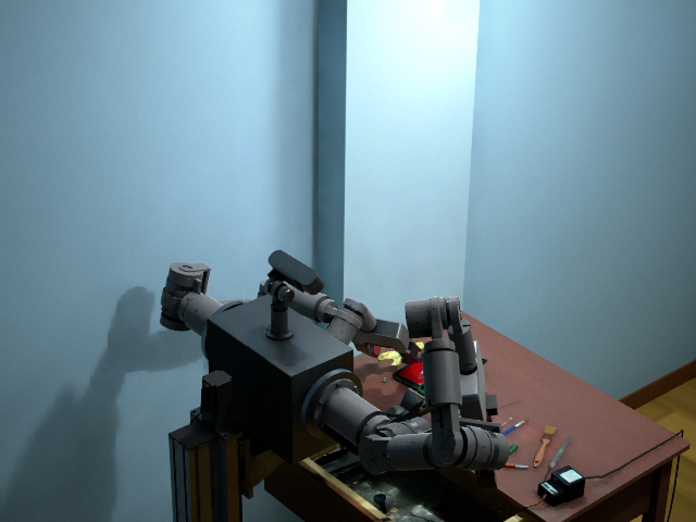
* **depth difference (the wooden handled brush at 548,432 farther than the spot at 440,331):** 1.01 m
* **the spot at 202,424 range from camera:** 3.54 m
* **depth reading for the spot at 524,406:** 4.21 m
